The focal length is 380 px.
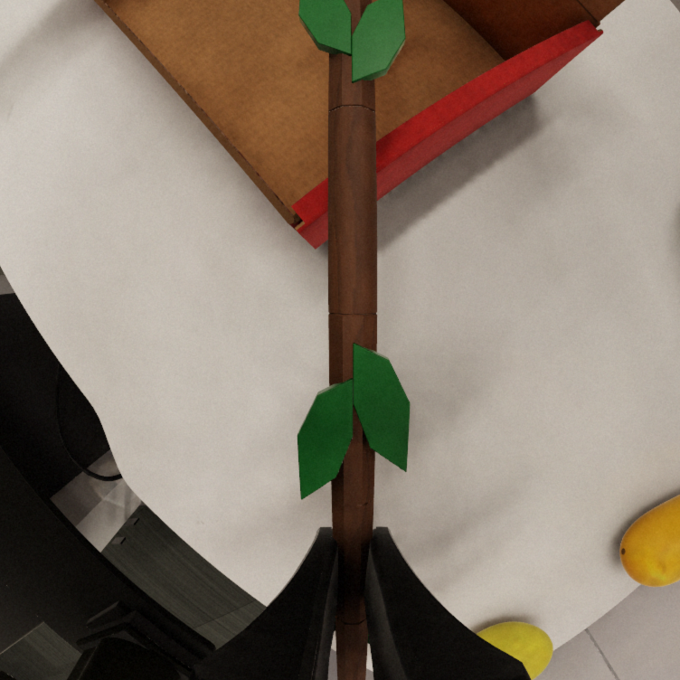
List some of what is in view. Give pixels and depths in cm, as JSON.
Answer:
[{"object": "twig", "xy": [356, 36], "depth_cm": 7.1}]

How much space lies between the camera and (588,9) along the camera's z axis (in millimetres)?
94

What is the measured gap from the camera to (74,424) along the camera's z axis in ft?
1.321

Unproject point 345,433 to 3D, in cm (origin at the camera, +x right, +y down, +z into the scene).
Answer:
(0.1, 2.2, 8.6)

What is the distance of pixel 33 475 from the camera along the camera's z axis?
11.73 inches

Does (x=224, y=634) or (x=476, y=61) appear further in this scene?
(x=224, y=634)

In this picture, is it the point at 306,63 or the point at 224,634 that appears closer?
the point at 306,63

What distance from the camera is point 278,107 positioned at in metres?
0.175

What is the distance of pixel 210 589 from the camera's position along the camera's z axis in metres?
1.101

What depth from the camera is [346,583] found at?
9.5cm

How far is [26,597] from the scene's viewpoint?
8.81 inches

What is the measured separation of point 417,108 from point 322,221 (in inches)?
4.14

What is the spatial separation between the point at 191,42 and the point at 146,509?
1260 mm

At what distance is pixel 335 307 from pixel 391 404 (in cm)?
2.5

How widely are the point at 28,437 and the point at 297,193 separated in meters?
0.402

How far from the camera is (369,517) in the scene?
93mm

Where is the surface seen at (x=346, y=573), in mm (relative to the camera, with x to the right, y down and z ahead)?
(2, 66, 95)

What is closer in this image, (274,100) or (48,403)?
(274,100)
